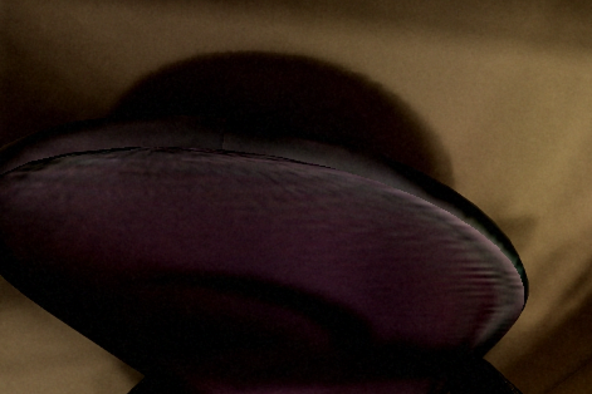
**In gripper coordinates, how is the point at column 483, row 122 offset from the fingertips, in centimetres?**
Right 3.3 centimeters, up 6.2 centimeters, forward 0.7 centimeters

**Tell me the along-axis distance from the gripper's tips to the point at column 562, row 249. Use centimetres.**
About 3.7 centimeters

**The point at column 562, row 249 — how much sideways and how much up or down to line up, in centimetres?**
Right 7.7 centimeters, up 1.0 centimeters

